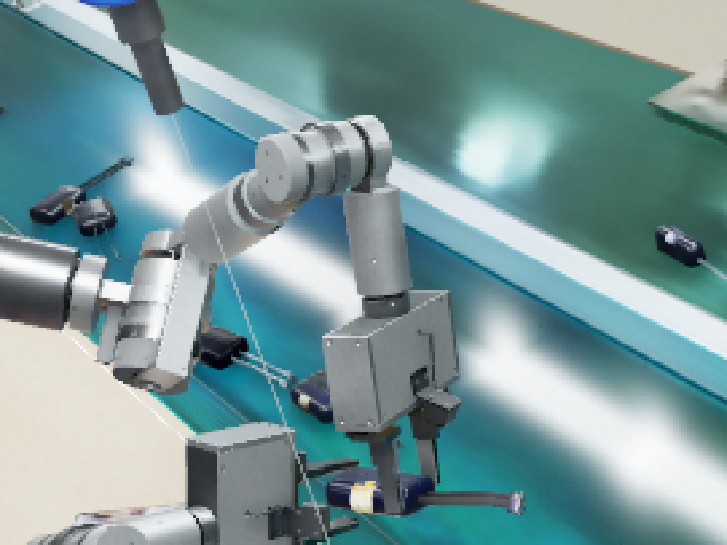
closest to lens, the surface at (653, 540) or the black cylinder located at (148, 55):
The black cylinder located at (148, 55).
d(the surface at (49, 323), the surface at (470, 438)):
0.61 m.
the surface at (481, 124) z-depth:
2.89 m.
